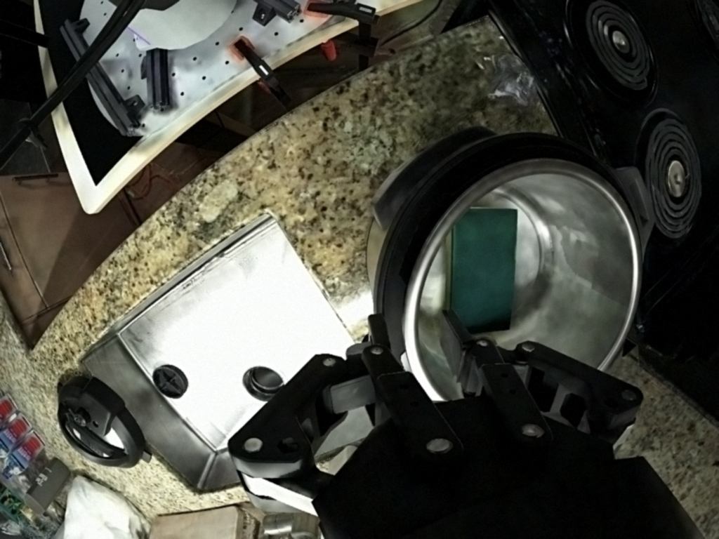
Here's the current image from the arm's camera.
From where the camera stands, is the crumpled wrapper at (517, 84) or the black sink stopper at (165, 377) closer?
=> crumpled wrapper
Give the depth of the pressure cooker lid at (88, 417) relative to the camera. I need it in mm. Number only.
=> 386
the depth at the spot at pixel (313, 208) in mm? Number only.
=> 374
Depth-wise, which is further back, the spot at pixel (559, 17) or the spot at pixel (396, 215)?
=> spot at pixel (559, 17)
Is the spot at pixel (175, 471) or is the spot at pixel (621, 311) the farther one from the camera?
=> spot at pixel (175, 471)
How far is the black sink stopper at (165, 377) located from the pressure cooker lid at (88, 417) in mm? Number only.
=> 212
